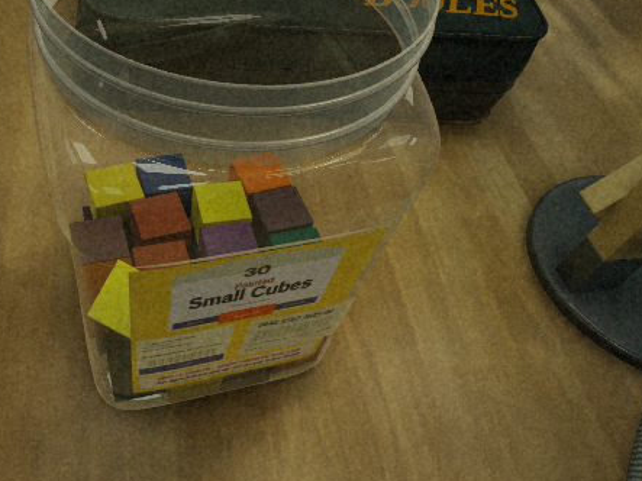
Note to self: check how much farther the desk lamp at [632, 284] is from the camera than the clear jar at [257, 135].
24.0cm.
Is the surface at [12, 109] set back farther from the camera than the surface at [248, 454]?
Yes.
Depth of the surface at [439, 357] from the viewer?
32.9cm.
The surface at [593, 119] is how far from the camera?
49.0cm.
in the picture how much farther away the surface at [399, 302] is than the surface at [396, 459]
5.6cm.
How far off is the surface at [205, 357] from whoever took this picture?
23.7cm.
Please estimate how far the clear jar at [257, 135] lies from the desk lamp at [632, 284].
31.1cm.
